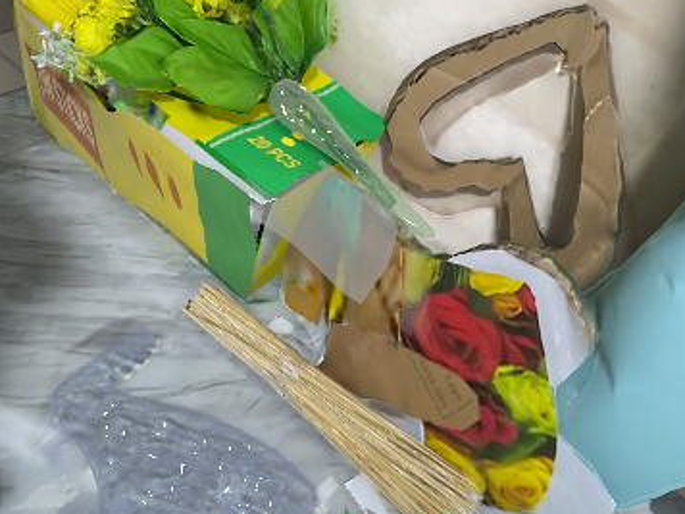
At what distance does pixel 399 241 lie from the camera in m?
0.343

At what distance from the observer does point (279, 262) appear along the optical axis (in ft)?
1.330

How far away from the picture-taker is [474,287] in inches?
12.02

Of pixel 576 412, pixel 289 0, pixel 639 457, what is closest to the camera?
pixel 639 457

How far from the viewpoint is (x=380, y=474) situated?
0.339 meters

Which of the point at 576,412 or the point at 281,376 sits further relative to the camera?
the point at 281,376

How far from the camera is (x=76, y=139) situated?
1.327 feet

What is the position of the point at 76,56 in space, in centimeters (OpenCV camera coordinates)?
(-12.9, -9.8, 30.3)

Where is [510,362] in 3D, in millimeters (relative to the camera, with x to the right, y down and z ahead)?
(89, 56, 305)

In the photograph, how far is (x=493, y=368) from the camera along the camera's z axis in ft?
1.030

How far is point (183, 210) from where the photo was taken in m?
0.366

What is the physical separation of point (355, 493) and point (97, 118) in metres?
0.263

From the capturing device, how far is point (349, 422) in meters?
0.350

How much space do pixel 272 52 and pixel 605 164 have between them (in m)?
0.191

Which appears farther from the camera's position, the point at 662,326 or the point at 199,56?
the point at 199,56

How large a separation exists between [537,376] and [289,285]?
177 mm

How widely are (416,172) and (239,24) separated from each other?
135 mm

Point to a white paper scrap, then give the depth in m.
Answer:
[364, 491], 0.341 m
